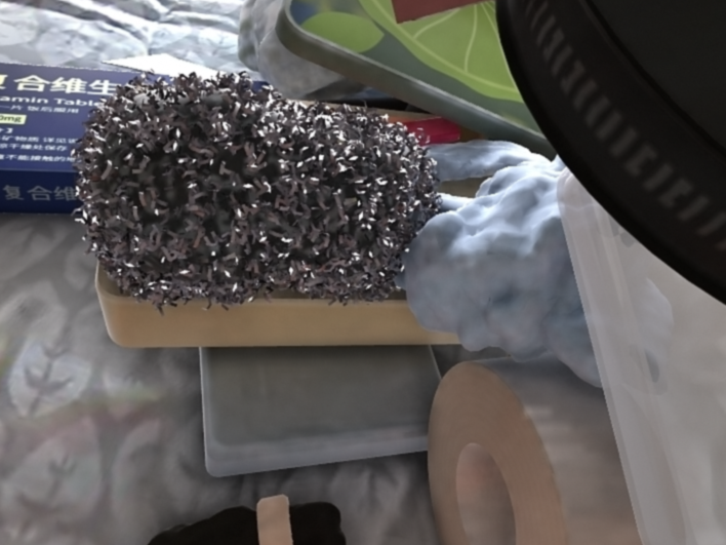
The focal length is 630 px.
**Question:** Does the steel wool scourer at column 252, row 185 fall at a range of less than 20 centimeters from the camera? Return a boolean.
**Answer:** true

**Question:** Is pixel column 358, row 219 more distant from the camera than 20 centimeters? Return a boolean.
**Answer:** false

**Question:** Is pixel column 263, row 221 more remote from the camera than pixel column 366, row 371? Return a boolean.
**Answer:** false

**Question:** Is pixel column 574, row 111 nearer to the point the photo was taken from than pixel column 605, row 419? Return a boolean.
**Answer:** true

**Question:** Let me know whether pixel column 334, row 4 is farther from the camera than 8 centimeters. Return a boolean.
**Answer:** true

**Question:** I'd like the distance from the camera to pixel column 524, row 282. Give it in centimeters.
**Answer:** 11.3

